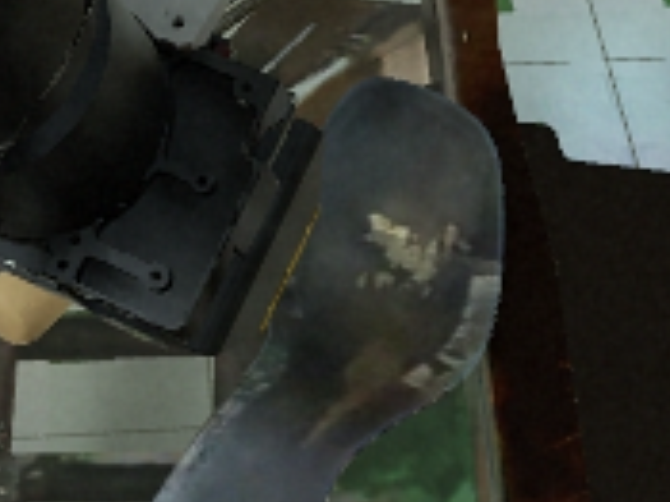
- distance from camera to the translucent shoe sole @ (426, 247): 57.4 cm
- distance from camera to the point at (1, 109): 30.7 cm
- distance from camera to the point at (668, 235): 86.1 cm
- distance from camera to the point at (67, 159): 33.9 cm
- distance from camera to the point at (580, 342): 81.4 cm
